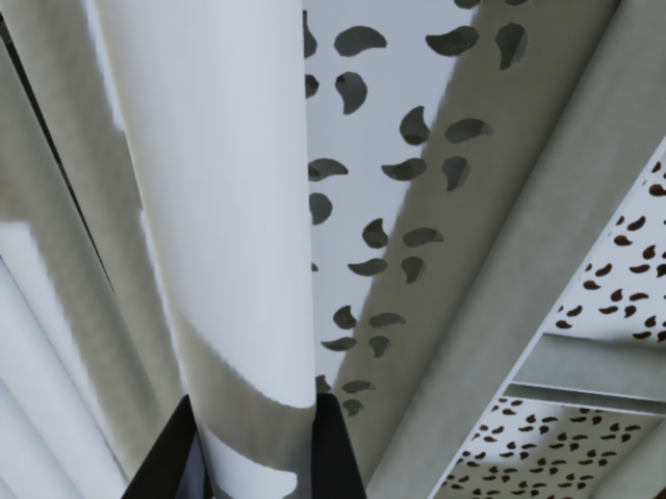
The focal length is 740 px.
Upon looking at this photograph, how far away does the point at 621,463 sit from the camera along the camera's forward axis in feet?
1.490

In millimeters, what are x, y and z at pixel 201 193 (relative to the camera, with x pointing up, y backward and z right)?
(5, -67, -12)

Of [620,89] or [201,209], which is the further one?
[620,89]

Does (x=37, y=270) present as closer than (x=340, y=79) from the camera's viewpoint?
Yes

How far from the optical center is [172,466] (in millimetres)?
95

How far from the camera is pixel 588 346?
367 millimetres

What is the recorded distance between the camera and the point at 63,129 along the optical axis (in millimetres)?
125

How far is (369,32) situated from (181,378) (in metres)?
0.091

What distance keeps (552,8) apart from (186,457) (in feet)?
0.305

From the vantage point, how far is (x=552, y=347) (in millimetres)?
361

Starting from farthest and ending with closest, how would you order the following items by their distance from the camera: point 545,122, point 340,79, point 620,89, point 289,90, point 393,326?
point 340,79, point 393,326, point 545,122, point 620,89, point 289,90

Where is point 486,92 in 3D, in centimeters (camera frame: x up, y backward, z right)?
(2.9, -13.7, 2.8)

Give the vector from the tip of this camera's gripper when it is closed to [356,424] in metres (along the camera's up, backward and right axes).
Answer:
(-0.026, -0.102, 0.018)

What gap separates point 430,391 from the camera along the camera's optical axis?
0.640ft

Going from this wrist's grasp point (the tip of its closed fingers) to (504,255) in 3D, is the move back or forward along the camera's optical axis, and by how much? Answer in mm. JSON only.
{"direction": "forward", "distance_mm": 43}

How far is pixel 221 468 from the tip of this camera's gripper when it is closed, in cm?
1.4

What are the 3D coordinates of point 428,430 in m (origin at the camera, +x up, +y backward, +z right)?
(-0.047, -0.192, 0.025)

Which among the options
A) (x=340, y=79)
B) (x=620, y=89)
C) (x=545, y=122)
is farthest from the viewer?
(x=340, y=79)

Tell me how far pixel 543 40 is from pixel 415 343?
0.288 feet

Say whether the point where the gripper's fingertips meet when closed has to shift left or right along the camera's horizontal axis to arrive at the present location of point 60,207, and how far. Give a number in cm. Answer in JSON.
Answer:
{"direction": "left", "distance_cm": 4.2}

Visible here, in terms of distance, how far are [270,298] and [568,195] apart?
0.076m

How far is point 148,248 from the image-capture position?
14.6 cm

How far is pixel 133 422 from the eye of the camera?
190 mm

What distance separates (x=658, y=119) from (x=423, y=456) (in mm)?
114

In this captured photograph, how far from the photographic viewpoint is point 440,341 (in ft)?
0.625

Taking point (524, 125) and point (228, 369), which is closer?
point (228, 369)
